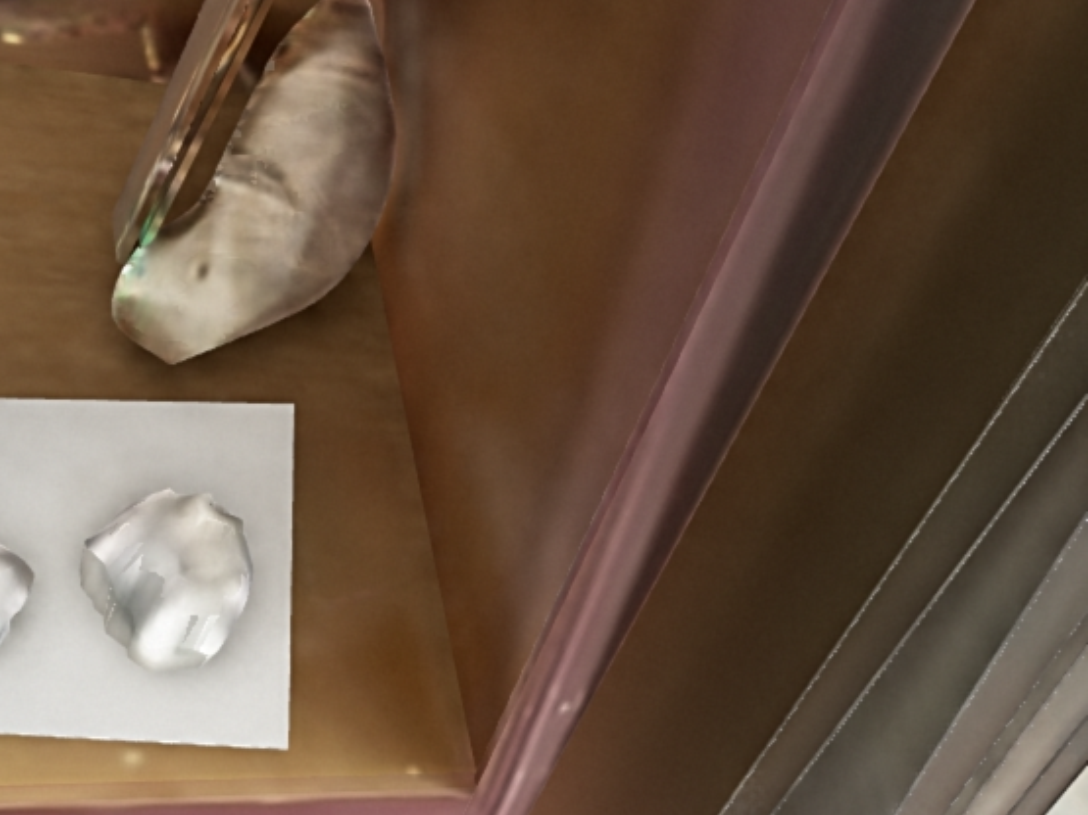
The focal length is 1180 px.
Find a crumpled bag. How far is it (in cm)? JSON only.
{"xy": [216, 281], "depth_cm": 40.9}
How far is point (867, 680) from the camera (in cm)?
28.8
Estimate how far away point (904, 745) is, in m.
0.343
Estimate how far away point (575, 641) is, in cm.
29.4
